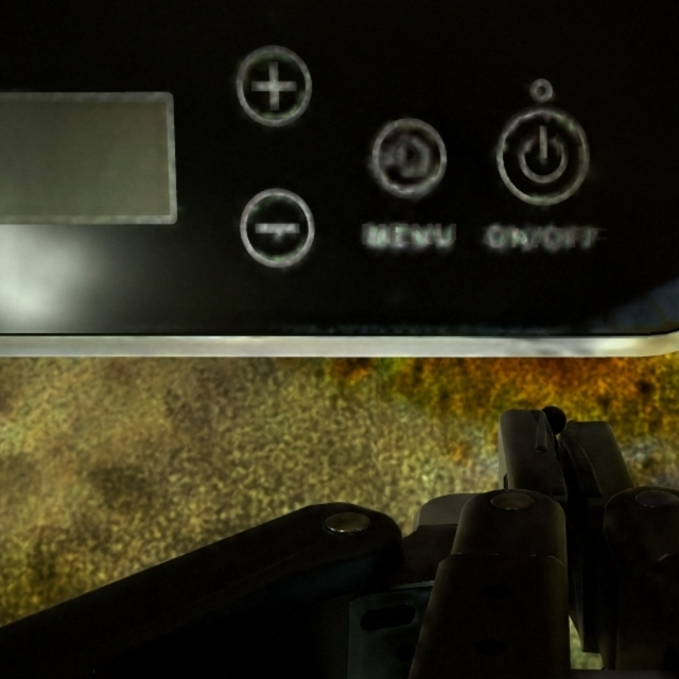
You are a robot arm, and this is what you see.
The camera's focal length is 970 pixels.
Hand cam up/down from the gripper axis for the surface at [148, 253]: Up
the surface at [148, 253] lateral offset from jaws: Left by 71 mm
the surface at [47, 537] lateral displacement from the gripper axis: Left by 103 mm
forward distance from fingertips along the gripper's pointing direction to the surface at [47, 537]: 44 mm
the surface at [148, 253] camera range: 175 mm
